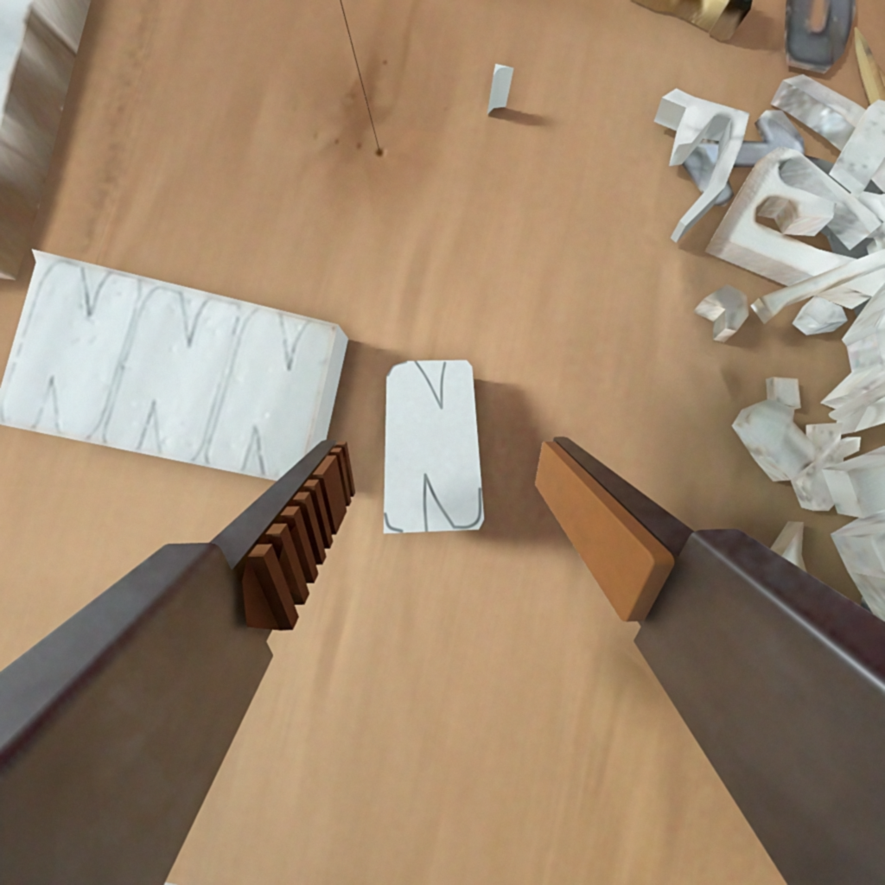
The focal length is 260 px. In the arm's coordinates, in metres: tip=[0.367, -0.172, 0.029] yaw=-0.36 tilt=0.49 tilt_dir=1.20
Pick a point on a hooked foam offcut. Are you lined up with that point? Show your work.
Hooked foam offcut: pixel (698, 124)
Where the gripper would land: (443, 463)
Offset right in the picture ≈ 0.113 m
Offset up in the picture ≈ 0.143 m
Picture right, in the arm's axes = (cos(yaw), sin(yaw)) = (cos(-0.36), sin(-0.36)) = (0.936, -0.352)
Picture up, in the arm's axes = (-sin(yaw), cos(yaw)) = (0.352, 0.936)
Move = offset right · picture right + offset up · picture up = 0.113 · (0.936, -0.352) + 0.143 · (0.352, 0.936) = (0.156, 0.094) m
Goal = tip + move = (0.367, -0.172) + (0.156, 0.094) = (0.523, -0.078) m
Distance to move = √(0.156² + 0.094²) = 0.182 m
Lined up (within 0.02 m)? 0.182 ≥ 0.02, so no
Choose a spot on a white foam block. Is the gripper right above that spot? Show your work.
White foam block: pixel (267, 395)
Where the gripper would land: (443, 463)
Offset right in the picture ≈ -0.066 m
Offset up in the picture ≈ 0.027 m
Picture right, in the arm's axes = (cos(yaw), sin(yaw)) = (cos(-0.36), sin(-0.36)) = (0.936, -0.352)
Picture up, in the arm's axes = (-sin(yaw), cos(yaw)) = (0.352, 0.936)
Move = offset right · picture right + offset up · picture up = -0.066 · (0.936, -0.352) + 0.027 · (0.352, 0.936) = (-0.052, 0.049) m
Goal = tip + move = (0.367, -0.172) + (-0.052, 0.049) = (0.315, -0.123) m
Distance to move = √((-0.052)² + 0.049²) = 0.071 m
Lined up (within 0.02 m)? 0.071 ≥ 0.02, so no
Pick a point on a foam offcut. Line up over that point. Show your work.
Foam offcut: pixel (838, 124)
Where the gripper would land: (443, 463)
Offset right in the picture ≈ 0.182 m
Offset up in the picture ≈ 0.147 m
Picture right, in the arm's axes = (cos(yaw), sin(yaw)) = (cos(-0.36), sin(-0.36)) = (0.936, -0.352)
Picture up, in the arm's axes = (-sin(yaw), cos(yaw)) = (0.352, 0.936)
Move = offset right · picture right + offset up · picture up = 0.182 · (0.936, -0.352) + 0.147 · (0.352, 0.936) = (0.222, 0.074) m
Goal = tip + move = (0.367, -0.172) + (0.222, 0.074) = (0.589, -0.098) m
Distance to move = √(0.222² + 0.074²) = 0.234 m
Lined up already (within 0.02 m)? 0.234 ≥ 0.02, so no
